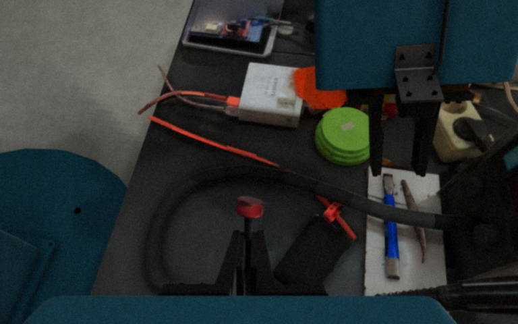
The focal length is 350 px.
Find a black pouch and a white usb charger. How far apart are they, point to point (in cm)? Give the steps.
Black pouch: at (311, 257), depth ≈ 39.2 cm
White usb charger: at (266, 105), depth ≈ 47.6 cm
Difference across the image ≈ 19.2 cm
Depth difference = 47.6 - 39.2 = 8.4 cm
Distance = √(difference across the image² + depth difference²) = √(19.2² + 8.4²) = 21.0 cm
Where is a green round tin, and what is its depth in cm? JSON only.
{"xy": [334, 158], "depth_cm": 45.4}
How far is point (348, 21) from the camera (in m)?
0.247
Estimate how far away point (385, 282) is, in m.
0.383
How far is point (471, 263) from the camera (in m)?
0.366
